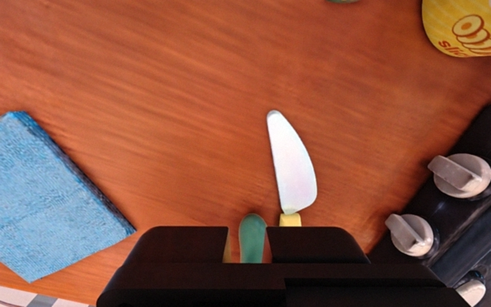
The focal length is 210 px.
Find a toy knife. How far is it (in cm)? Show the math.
Position in the image: (294, 159)
Edge pixels: (274, 169), (312, 165)
Size in pixels = √((312 − 274)² + (169 − 165)²) = 38 px
True size ≈ 2.5 cm
Distance = focal length × true size / size in pixels = 210 × 2.5 / 38 = 13.8 cm
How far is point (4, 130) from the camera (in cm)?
12.6
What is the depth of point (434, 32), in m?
0.113
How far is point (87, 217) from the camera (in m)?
0.149
